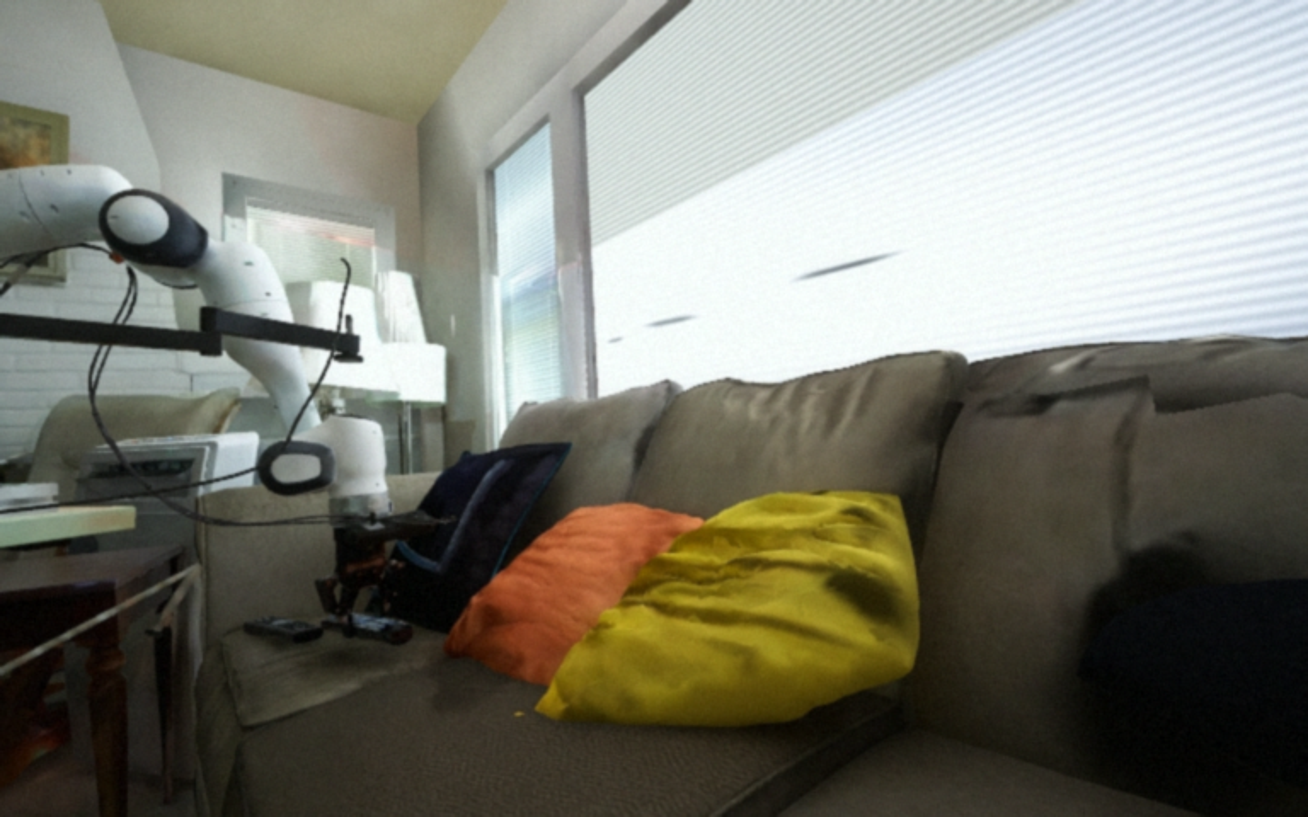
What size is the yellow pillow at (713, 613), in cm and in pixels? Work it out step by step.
Physical size ≈ 35.4 cm
Endpoints: (596, 624), (917, 594)
Size in pixels = √((917 − 596)² + (624 − 594)²) = 322 px
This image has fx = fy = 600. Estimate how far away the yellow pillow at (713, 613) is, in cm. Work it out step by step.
Depth = focal length × physical size / size in pixels = 600 × 35.4 / 322 = 66.0 cm
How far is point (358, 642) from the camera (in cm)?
102.6
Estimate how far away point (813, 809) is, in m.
0.50
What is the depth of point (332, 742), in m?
0.65
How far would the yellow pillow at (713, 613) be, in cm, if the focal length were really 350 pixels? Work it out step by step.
Depth = focal length × physical size / size in pixels = 350 × 35.4 / 322 = 38.5 cm
